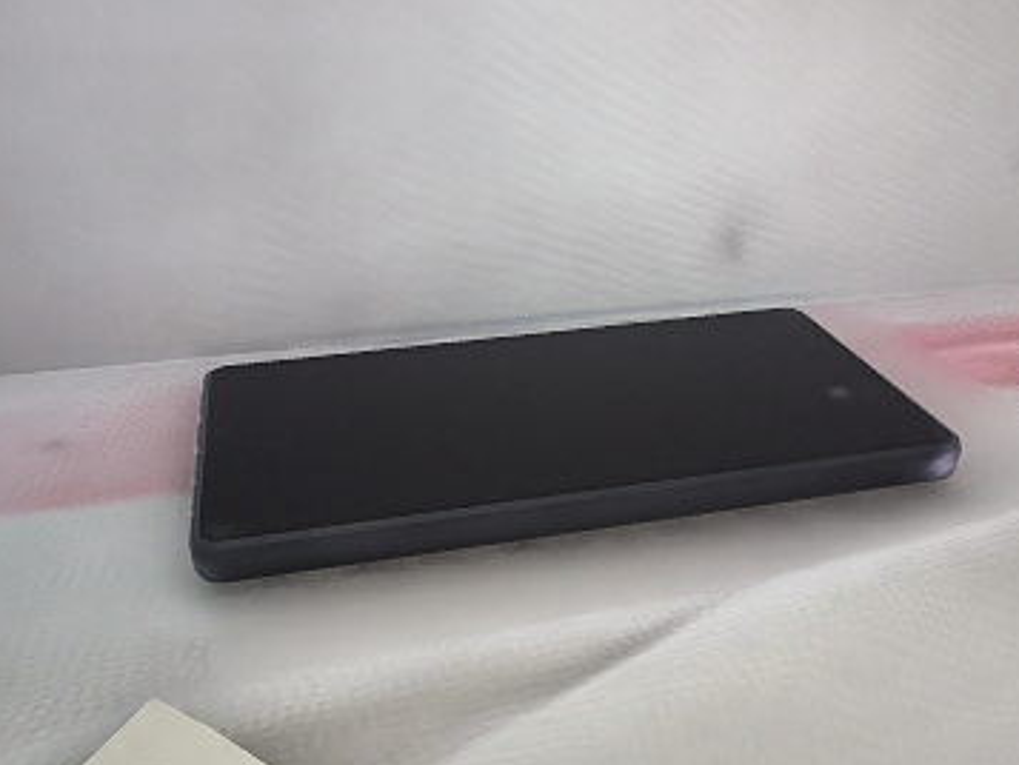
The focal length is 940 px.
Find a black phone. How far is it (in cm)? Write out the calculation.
Pixel: (523, 426)
Edge pixels: (194, 478), (888, 379)
Apparent size = sqrt((888 - 194)^2 + (478 - 379)^2) = 701 px
Actual size: about 15.5 cm
Distance = focal length * actual size / apparent size = 940 * 15.5 / 701 = 20.8 cm
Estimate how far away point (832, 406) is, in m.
0.21
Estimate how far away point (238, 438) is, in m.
0.20
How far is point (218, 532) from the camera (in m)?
0.17
